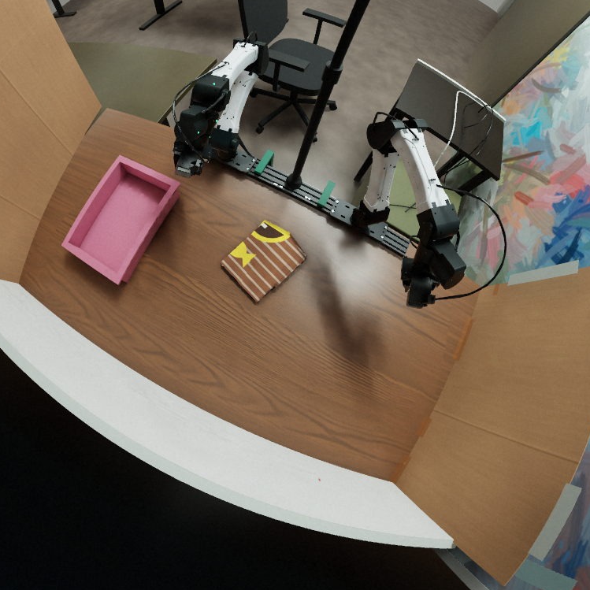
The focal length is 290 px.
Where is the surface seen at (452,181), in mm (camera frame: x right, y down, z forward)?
(1116, -805, 1763)

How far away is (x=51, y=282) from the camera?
2.619 ft

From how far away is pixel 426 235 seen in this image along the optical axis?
553 mm

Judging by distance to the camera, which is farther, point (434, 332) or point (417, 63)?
point (417, 63)

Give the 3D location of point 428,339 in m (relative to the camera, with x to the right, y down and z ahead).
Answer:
(0.465, 0.154, 0.944)

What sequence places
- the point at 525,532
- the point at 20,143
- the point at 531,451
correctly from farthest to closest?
the point at 20,143 → the point at 531,451 → the point at 525,532

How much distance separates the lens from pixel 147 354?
32.38 inches

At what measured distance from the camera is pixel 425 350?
3.077 feet

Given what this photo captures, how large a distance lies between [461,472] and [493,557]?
0.946 ft

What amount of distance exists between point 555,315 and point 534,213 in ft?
1.62

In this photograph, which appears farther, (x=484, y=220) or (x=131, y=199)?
(x=484, y=220)

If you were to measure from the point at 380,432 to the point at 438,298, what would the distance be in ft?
1.74

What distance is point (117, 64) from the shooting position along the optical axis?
94.2 cm

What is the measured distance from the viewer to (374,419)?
887 millimetres

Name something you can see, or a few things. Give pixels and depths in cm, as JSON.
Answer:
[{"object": "tub", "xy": [110, 247], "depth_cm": 84.0}]

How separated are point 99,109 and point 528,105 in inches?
84.66

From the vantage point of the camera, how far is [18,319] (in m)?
0.55

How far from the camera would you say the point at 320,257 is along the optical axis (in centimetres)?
92.9
